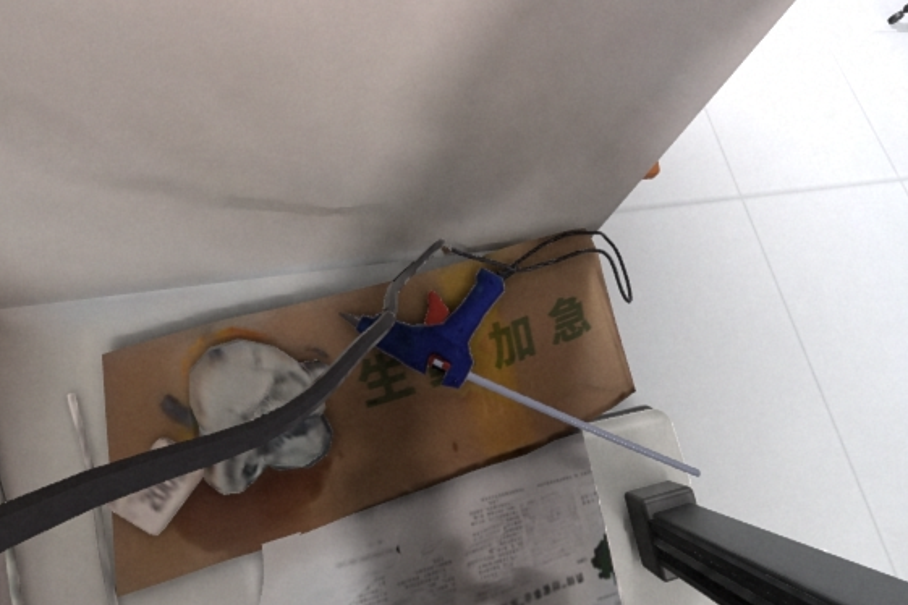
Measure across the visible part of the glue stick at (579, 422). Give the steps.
Real size ≈ 23.7 cm
Opposite edges: (468, 375), (700, 475)
Size in the image = √((700 − 468)² + (475 − 375)²) = 253 px
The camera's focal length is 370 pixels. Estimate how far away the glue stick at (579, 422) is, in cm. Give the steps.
Depth = focal length × real size / size in the image = 370 × 23.7 / 253 = 34.7 cm
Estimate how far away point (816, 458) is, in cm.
118.0
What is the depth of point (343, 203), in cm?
26.6
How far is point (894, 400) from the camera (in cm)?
128.0
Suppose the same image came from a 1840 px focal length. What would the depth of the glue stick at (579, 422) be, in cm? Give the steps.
Depth = focal length × real size / size in the image = 1840 × 23.7 / 253 = 172.4 cm
